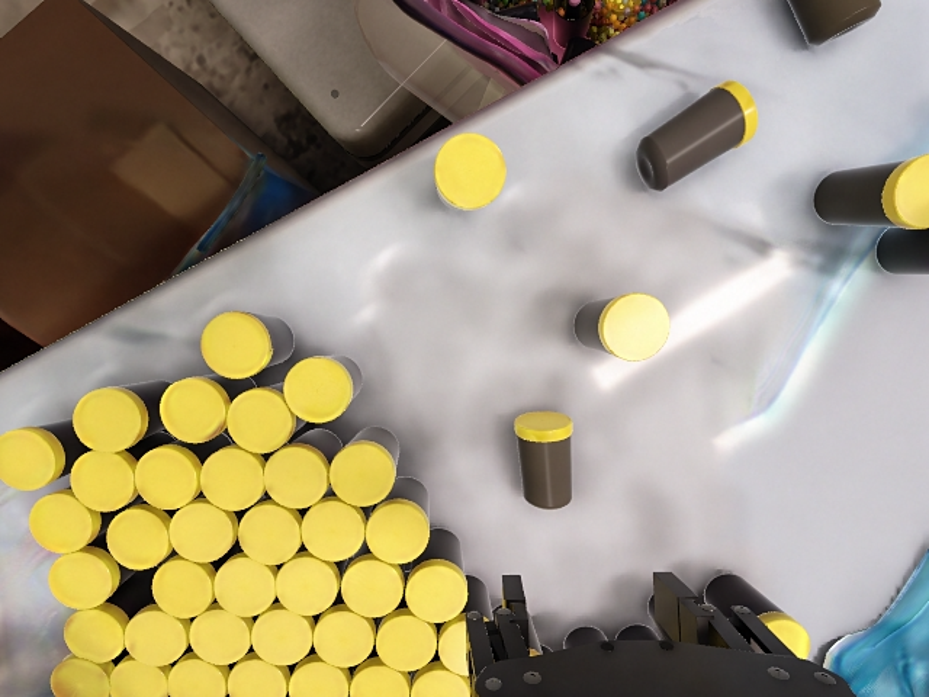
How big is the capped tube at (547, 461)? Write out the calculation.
Physical size ≈ 5.5 cm
Edge pixels: (541, 411), (553, 509)
Size in pixels = √((553 − 541)² + (509 − 411)²) = 99 px
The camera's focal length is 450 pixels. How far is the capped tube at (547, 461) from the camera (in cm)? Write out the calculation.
Depth = focal length × physical size ÷ size in pixels = 450 × 5.5 ÷ 99 = 25.0 cm
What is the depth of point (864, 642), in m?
0.284
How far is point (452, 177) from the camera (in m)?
0.200
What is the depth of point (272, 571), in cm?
23.4
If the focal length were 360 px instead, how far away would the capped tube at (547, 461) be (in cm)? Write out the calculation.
Depth = focal length × physical size ÷ size in pixels = 360 × 5.5 ÷ 99 = 20.0 cm
